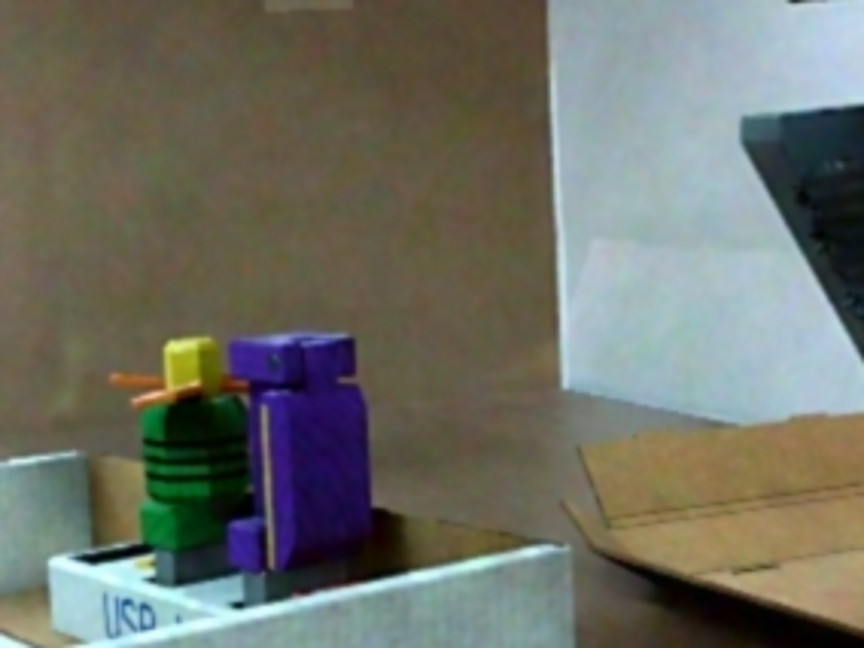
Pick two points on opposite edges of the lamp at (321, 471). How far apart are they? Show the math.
Real size ≈ 4.0 cm
Edge pixels: (253, 471), (370, 471)
Size in the image = 370 − 253 = 117 px
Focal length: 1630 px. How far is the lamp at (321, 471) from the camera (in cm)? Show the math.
Distance = focal length × real size ÷ size in the image = 1630 × 4.0 ÷ 117 = 55.7 cm
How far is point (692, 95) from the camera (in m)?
1.144
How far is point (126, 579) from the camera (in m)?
0.590
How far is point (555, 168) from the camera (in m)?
1.356
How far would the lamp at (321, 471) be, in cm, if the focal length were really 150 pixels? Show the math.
Distance = focal length × real size ÷ size in the image = 150 × 4.0 ÷ 117 = 5.1 cm
